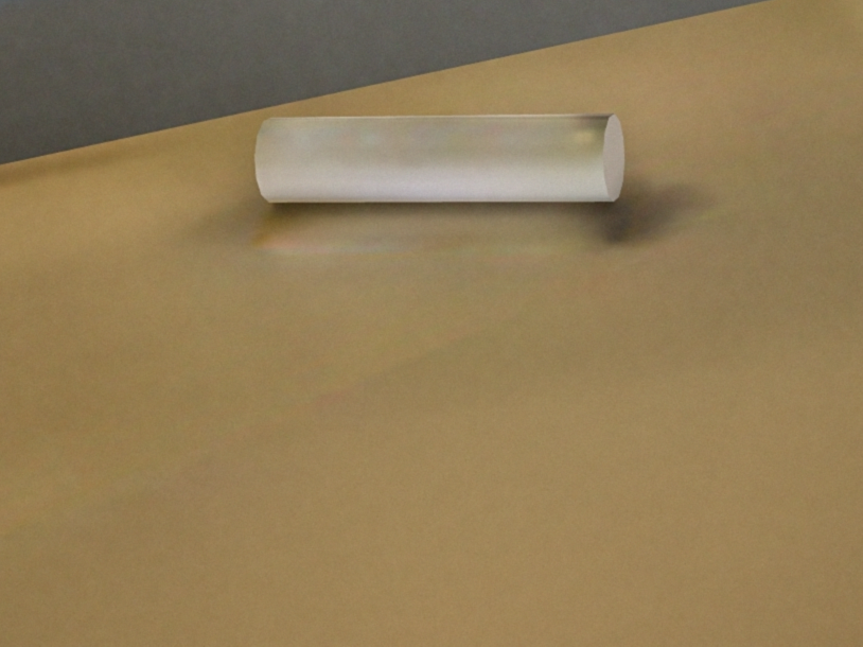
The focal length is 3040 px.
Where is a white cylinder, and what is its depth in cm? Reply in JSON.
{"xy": [334, 155], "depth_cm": 49.0}
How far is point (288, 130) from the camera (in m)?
0.495
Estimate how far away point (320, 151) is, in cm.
49.1
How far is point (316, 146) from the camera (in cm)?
49.2
